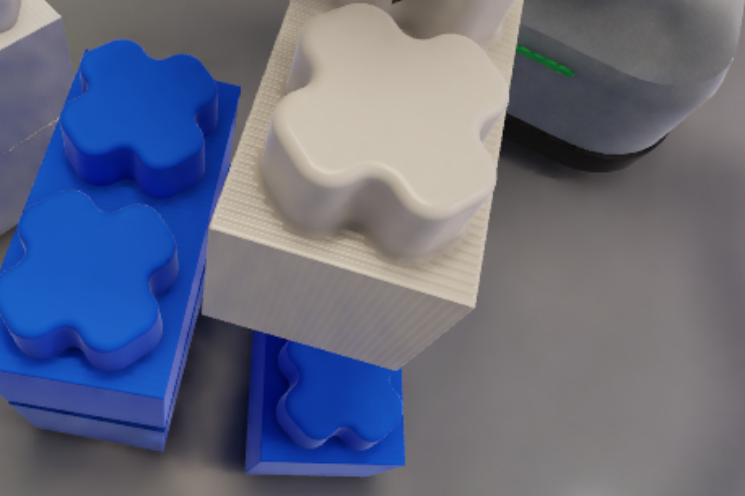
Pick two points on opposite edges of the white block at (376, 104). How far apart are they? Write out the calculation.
True span ~ 15.0 cm
Endpoints: (261, 81), (502, 130)
Span in pixels = sqrt((502 - 261)**2 + (130 - 81)**2) = 246 px
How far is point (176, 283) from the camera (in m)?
0.56
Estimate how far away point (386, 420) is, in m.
0.65
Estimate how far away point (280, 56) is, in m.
0.41
